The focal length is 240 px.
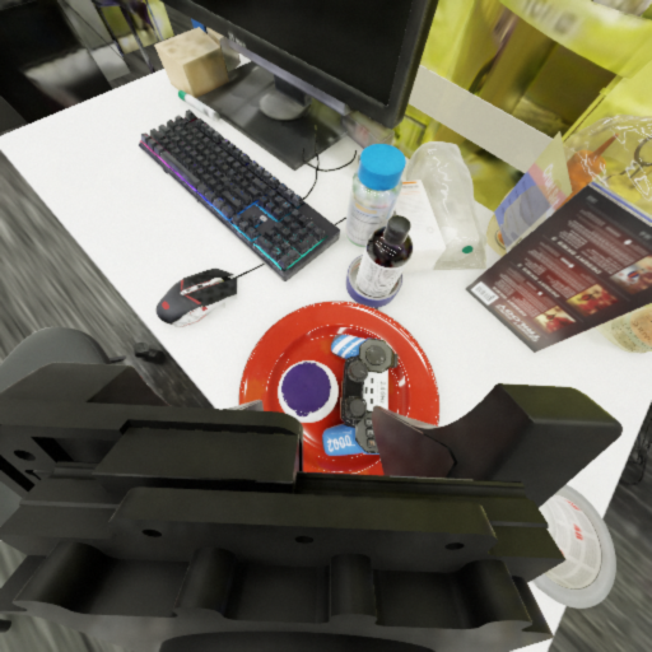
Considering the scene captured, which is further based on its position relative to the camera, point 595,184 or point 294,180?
point 294,180

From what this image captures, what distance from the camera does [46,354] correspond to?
63.7cm

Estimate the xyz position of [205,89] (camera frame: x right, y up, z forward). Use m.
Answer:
(-0.276, 0.542, 0.541)

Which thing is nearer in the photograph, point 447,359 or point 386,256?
point 386,256

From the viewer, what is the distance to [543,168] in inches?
12.49

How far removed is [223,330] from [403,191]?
0.362m

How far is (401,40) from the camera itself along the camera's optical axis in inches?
10.53

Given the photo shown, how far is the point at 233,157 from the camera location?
456 millimetres

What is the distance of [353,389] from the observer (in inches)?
11.51

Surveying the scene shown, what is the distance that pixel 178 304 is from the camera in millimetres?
332

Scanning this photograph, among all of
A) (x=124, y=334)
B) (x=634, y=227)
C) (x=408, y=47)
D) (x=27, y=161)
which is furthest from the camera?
(x=124, y=334)

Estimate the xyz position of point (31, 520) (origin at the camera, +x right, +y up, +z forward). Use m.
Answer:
(-0.042, -0.028, 0.034)

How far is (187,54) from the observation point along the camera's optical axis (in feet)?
1.635

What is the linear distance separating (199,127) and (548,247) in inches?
25.37

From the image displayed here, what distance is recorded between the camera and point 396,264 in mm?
288

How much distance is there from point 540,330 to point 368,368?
10.30 inches

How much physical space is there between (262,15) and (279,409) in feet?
1.870
